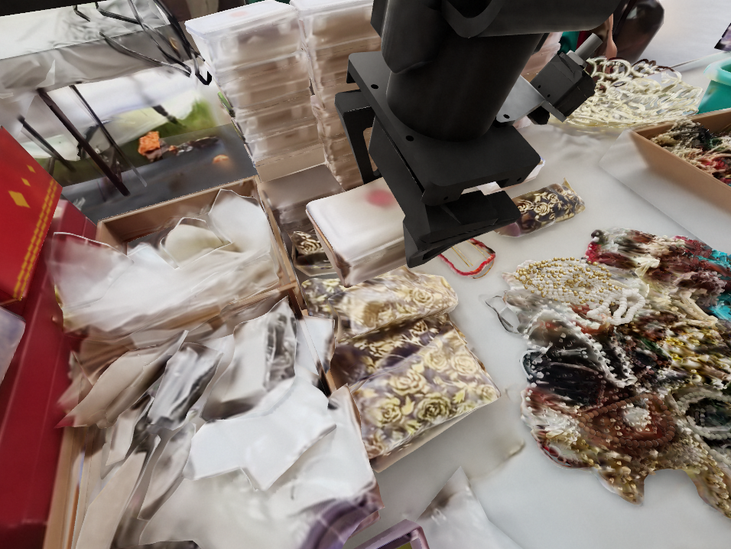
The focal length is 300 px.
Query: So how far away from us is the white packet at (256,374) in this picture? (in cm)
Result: 26.5 cm.
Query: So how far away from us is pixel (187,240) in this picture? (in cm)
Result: 37.2 cm.
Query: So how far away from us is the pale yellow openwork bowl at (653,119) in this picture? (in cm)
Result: 54.2 cm.
